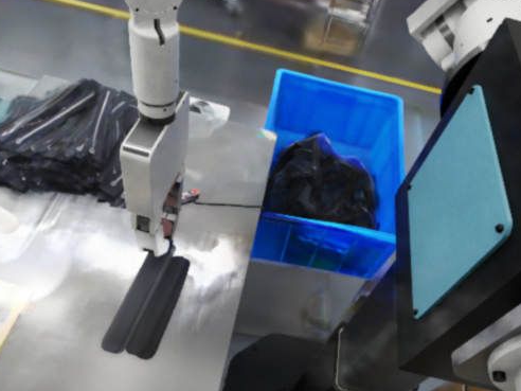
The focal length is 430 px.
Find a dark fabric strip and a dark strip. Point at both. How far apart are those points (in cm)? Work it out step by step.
Dark fabric strip: pixel (146, 325), depth: about 69.3 cm
Dark strip: pixel (102, 112), depth: about 88.4 cm
Offset across the image: about 42.6 cm
Depth offset = 88.4 - 69.3 = 19.1 cm
Distance = sqrt(offset across the image^2 + depth offset^2) = sqrt(42.6^2 + 19.1^2) = 46.7 cm
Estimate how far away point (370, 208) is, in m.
1.22
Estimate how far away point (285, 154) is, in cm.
126.8
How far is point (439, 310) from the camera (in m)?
0.43
